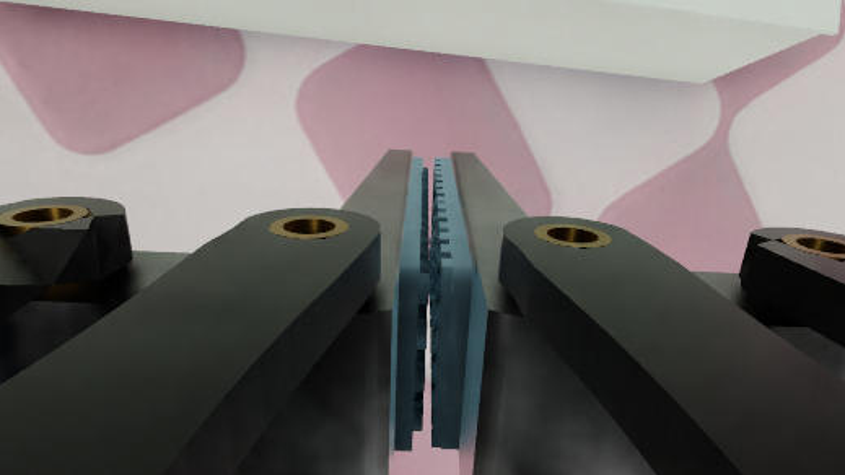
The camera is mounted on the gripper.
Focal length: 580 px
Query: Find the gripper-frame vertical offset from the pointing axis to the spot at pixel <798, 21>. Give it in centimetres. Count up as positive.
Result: +4
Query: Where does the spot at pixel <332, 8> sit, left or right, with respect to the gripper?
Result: left
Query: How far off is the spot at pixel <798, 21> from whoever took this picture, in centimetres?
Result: 16
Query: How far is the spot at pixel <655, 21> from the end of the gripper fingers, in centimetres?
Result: 10
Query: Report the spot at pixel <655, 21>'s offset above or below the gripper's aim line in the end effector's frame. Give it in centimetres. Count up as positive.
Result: +4
